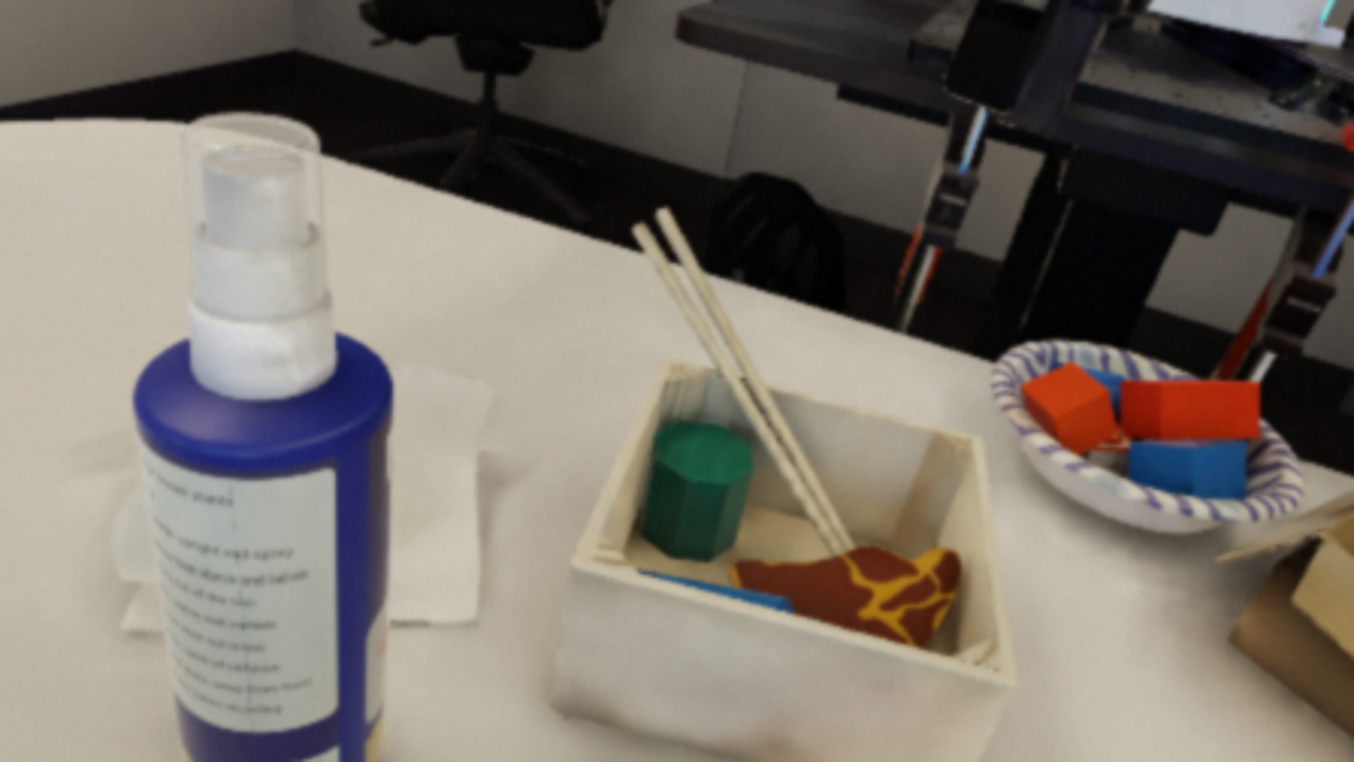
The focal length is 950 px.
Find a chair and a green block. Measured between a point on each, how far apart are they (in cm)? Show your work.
Chair: pixel (415, 13), depth ≈ 199.1 cm
Green block: pixel (690, 470), depth ≈ 35.9 cm
Difference across the image ≈ 96.8 cm
Depth difference = 199.1 − 35.9 = 163.2 cm
Straight-line distance = √(difference across the image² + depth difference²) = √(96.8² + 163.2²) = 189.7 cm
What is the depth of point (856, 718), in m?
0.28
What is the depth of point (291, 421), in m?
0.19
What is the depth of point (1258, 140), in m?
0.54
